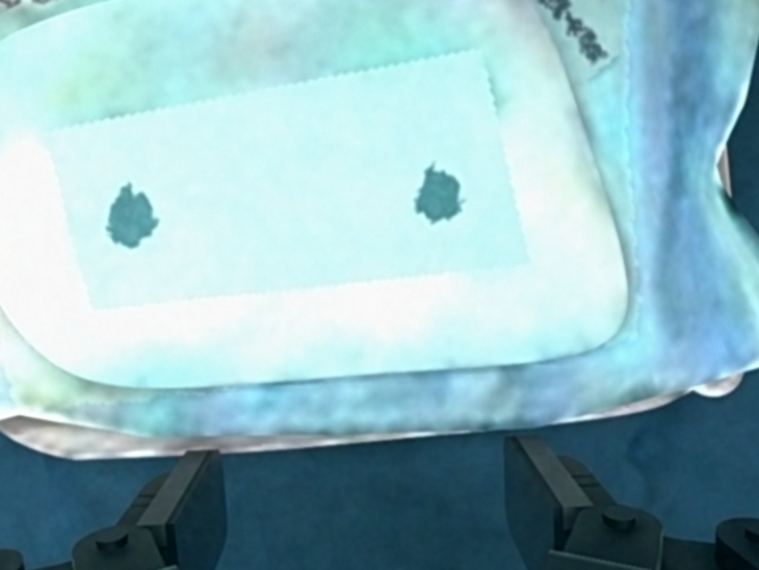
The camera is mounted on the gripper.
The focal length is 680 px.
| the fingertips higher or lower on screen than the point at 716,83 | Lower |
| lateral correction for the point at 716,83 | Right |
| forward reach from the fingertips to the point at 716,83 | 13 millimeters |
